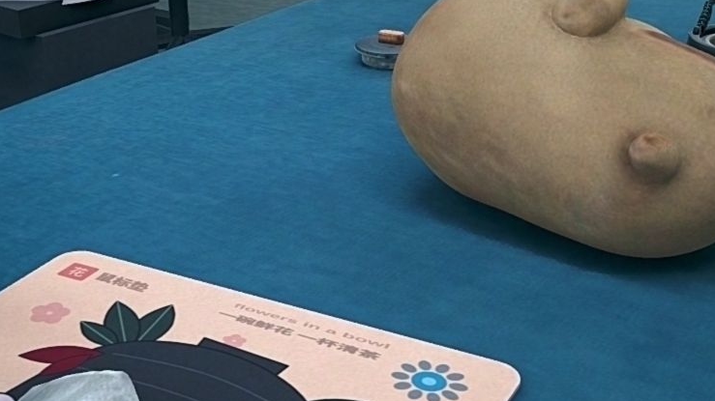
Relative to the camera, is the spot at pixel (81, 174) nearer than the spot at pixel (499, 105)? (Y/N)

N

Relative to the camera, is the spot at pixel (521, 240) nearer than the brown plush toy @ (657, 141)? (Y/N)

N

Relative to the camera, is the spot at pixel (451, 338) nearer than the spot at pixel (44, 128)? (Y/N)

Y

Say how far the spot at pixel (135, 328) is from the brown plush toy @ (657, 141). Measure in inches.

10.6 inches

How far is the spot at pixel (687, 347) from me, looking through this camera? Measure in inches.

20.8 inches

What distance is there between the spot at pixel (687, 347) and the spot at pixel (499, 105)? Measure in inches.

6.2 inches

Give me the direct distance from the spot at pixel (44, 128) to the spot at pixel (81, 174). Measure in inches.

3.8 inches

